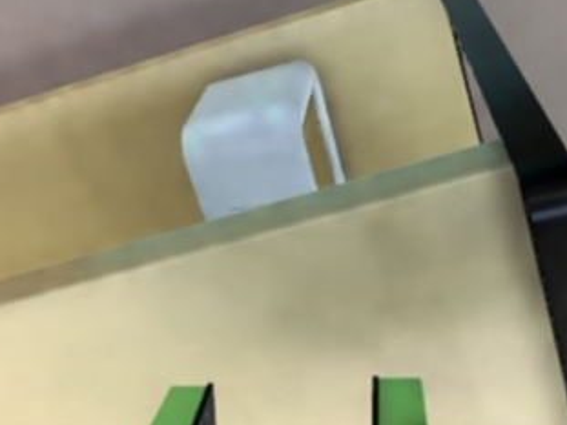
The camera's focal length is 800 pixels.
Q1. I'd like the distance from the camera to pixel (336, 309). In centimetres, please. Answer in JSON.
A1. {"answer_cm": 18.1}

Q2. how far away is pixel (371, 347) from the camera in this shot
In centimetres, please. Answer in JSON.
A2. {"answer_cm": 18.5}

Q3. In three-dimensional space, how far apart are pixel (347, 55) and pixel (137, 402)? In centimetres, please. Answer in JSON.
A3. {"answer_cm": 18.9}

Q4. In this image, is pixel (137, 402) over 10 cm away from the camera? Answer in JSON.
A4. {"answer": true}

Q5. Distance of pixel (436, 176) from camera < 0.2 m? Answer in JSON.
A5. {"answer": true}

